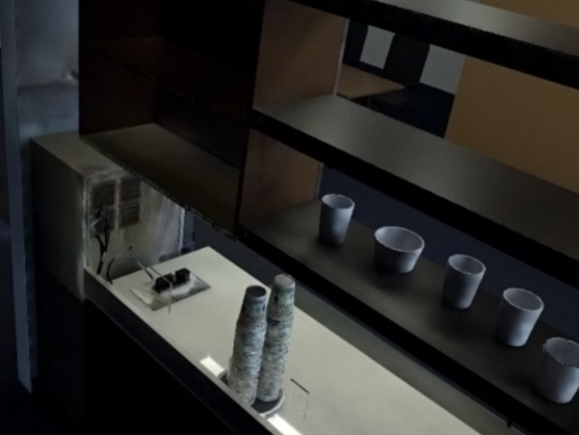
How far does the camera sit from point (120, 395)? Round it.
It's roughly 2.5 m from the lens.
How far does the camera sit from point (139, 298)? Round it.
It's roughly 2.5 m from the lens.
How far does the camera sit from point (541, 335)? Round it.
It's roughly 1.5 m from the lens.
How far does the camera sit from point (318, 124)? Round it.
It's roughly 1.5 m from the lens.
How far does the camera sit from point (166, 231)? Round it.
It's roughly 2.7 m from the lens.
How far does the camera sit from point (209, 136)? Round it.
It's roughly 2.2 m from the lens.
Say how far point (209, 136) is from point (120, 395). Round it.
It's about 1.0 m.
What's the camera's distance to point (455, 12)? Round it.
Looks like 1.3 m.
